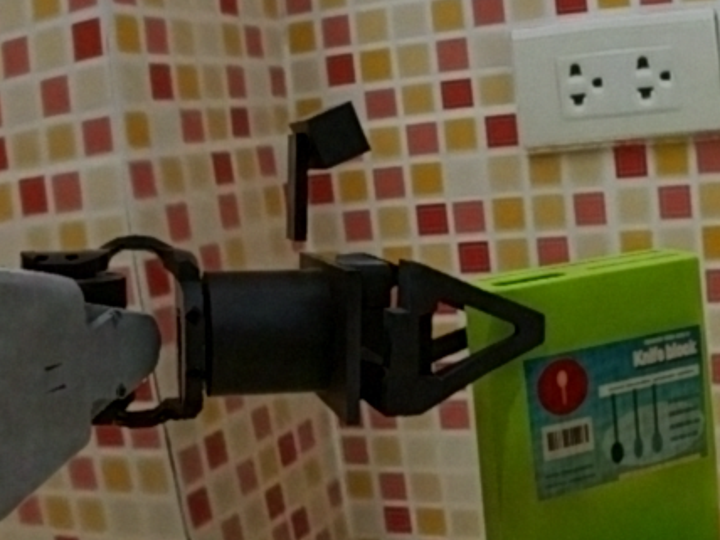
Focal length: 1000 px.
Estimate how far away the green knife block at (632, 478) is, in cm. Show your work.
Real size: about 12.7 cm
Edges: (483, 510), (716, 461)
Size in the image = sqrt((716 - 483)^2 + (510 - 461)^2) = 238 px
Distance = focal length * real size / size in the image = 1000 * 12.7 / 238 = 53.4 cm
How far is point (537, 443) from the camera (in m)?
0.482
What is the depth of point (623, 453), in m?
0.502
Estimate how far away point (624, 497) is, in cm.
50.7
